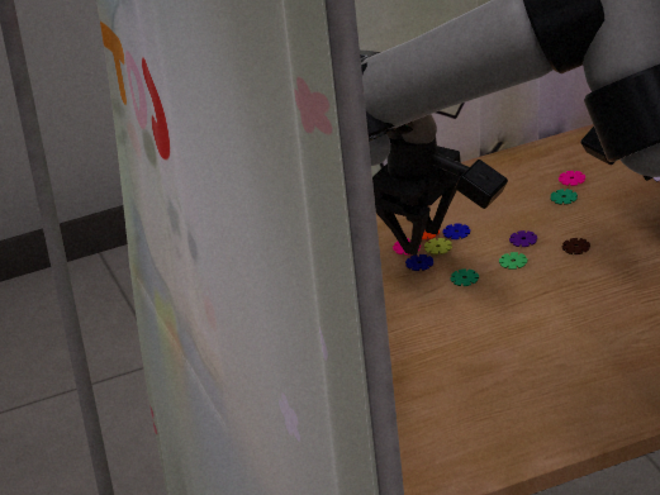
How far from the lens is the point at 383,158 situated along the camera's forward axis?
186.2cm

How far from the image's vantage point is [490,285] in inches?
91.63

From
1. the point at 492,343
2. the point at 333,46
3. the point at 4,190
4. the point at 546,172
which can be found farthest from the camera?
the point at 4,190

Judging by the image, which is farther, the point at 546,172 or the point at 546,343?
the point at 546,172

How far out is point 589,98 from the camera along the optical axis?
174.8 centimetres

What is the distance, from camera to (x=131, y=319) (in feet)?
11.924

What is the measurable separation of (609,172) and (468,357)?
403 mm

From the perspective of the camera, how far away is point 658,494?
311.2 centimetres

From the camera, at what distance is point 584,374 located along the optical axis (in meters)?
2.174

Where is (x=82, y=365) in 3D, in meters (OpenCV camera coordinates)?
(-0.310, 0.148, 2.567)

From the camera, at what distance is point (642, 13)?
1.724m

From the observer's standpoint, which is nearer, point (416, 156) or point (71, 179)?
point (416, 156)

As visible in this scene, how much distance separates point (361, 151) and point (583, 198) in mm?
1063

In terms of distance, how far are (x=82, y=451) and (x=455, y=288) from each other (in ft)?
3.872

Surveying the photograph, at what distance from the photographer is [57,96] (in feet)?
11.955

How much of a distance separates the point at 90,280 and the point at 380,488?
2198 millimetres

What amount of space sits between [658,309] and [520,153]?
1.232 ft

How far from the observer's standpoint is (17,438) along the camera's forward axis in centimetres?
338.1

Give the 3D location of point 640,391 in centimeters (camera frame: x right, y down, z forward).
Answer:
(32.5, 15.1, 214.0)

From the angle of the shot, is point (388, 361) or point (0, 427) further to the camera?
point (0, 427)

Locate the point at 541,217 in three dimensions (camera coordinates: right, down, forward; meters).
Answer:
(0.252, -0.036, 2.435)

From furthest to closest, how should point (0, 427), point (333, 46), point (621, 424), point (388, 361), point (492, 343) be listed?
point (0, 427)
point (492, 343)
point (621, 424)
point (388, 361)
point (333, 46)

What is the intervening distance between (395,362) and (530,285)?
0.201m
